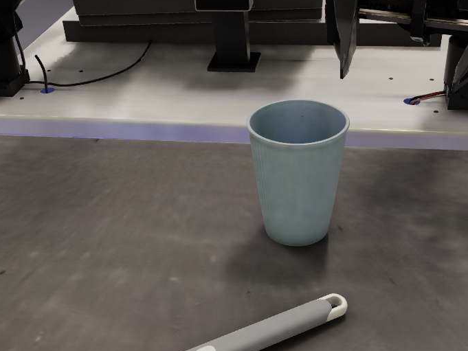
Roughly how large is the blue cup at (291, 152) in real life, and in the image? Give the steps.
Real size ≈ 12.4 cm
Opposite edges: (274, 240), (302, 98)
Size in the image = √((302 - 274)² + (240 - 98)²) = 145 px
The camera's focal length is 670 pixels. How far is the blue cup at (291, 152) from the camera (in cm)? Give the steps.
Distance from the camera = focal length × real size / size in the image = 670 × 12.4 / 145 = 57.3 cm
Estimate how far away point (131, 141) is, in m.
0.764
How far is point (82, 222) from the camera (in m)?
0.632
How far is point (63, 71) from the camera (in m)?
0.940
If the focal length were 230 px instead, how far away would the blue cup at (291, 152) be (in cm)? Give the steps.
Distance from the camera = focal length × real size / size in the image = 230 × 12.4 / 145 = 19.7 cm
